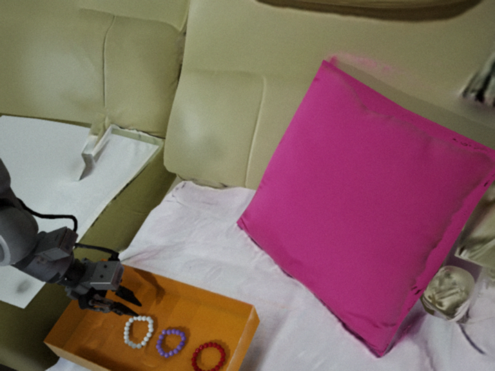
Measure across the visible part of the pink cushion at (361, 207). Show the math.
Real size ≈ 39.0 cm
Endpoints: (314, 295), (413, 112)
Size in the image = √((413 - 314)² + (295 - 112)²) = 208 px
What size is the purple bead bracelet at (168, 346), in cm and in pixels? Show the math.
Real size ≈ 5.7 cm
Endpoints: (165, 358), (175, 329)
Size in the image = √((175 - 165)² + (358 - 329)²) = 31 px
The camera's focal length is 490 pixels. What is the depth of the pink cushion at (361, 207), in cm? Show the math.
Distance from the camera = focal length × real size / size in the image = 490 × 39.0 / 208 = 91.9 cm
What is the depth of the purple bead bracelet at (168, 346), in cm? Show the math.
Distance from the camera = focal length × real size / size in the image = 490 × 5.7 / 31 = 90.1 cm
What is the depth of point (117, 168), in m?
1.284
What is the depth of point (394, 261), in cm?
85.7
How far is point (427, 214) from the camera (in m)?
0.846
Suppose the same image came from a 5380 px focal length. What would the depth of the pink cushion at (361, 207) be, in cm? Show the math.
Distance from the camera = focal length × real size / size in the image = 5380 × 39.0 / 208 = 1008.8 cm
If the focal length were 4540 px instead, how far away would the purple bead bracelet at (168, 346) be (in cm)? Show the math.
Distance from the camera = focal length × real size / size in the image = 4540 × 5.7 / 31 = 834.8 cm
